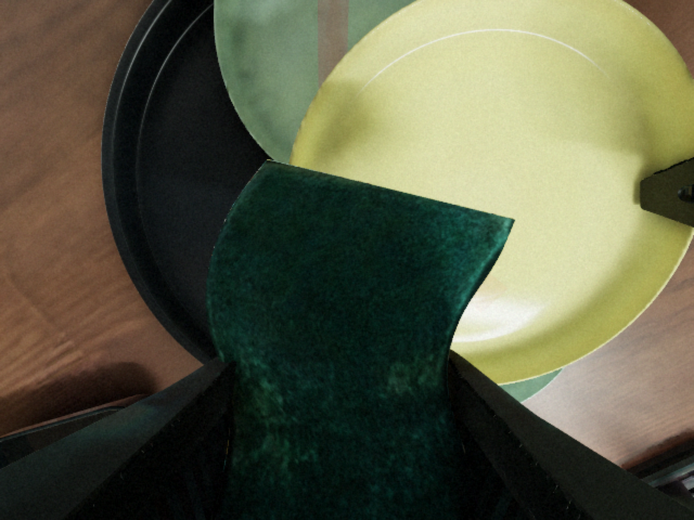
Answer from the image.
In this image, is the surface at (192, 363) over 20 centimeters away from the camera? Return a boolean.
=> true
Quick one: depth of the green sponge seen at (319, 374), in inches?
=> It's about 2.8 inches away.
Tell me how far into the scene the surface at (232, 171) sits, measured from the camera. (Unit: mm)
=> 245 millimeters or so.
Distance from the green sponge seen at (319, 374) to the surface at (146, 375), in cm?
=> They're about 30.4 centimeters apart.
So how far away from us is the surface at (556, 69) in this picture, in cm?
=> That's 13.9 centimeters.
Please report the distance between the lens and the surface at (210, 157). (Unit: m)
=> 0.243 meters or so.
